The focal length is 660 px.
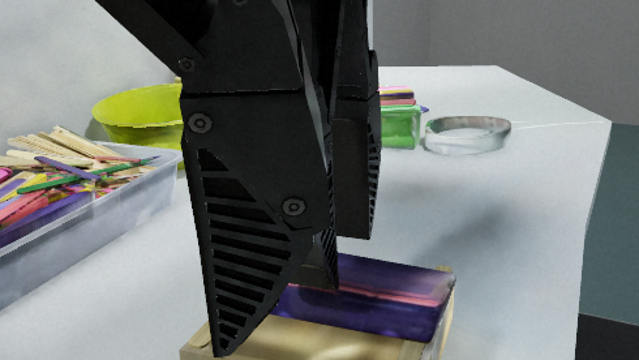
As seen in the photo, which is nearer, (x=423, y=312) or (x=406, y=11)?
(x=423, y=312)

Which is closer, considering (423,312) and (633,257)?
(423,312)

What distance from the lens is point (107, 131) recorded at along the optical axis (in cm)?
59.6

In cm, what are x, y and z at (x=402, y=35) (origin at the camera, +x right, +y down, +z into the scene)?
(26.4, -45.9, 211.5)

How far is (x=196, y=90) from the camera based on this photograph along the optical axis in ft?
0.406

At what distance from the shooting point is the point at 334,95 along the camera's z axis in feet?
0.894

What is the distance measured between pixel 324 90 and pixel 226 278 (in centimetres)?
13.4

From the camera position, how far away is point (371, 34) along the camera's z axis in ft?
4.648

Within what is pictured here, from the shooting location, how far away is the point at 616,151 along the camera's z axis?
192.6 cm

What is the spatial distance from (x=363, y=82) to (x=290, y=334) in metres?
0.127

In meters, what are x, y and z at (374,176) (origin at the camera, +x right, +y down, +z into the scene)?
(0.030, -0.002, 0.354)

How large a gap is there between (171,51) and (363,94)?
0.212 meters

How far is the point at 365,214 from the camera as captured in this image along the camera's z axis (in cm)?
34.4

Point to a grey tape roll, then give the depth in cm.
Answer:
(483, 146), 63.1 cm

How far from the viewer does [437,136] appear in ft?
2.083

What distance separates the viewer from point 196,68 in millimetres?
120

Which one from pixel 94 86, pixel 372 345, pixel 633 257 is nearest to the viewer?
pixel 372 345

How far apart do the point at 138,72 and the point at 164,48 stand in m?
0.603
